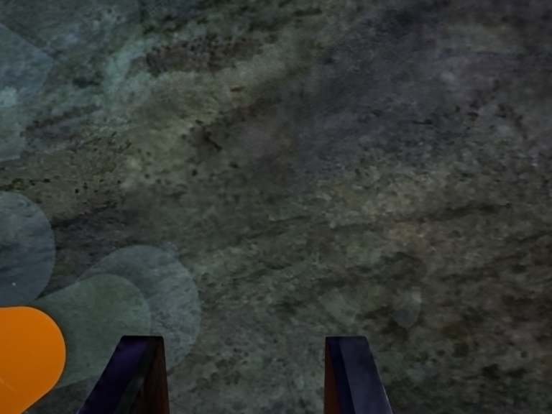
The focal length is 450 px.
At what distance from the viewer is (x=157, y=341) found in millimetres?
77

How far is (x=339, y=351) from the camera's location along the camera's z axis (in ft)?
0.245

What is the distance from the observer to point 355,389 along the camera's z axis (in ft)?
0.214

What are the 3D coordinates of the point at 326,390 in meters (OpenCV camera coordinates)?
(0.009, 0.033, 0.079)

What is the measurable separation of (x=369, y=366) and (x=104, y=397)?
0.130 ft

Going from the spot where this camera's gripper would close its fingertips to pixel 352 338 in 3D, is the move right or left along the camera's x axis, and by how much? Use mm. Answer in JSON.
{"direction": "right", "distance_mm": 18}

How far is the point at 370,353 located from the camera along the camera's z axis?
0.241 feet

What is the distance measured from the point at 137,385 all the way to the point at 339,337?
0.034 metres

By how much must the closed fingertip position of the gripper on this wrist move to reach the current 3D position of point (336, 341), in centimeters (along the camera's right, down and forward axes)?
(1.5, -0.9, -0.7)

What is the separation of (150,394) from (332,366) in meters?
0.029

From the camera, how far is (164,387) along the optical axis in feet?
0.265

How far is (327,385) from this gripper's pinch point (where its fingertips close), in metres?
0.015

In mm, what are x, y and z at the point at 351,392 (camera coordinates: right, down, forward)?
(11, 27, 65)

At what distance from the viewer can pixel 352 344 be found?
0.250 ft

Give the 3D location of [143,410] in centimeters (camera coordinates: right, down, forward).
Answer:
(-2.0, 3.0, 6.6)

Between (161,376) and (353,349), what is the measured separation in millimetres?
33

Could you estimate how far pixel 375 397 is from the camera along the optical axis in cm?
6.4

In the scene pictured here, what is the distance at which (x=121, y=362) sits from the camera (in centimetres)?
7.1

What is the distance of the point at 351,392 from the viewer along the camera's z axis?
65 millimetres
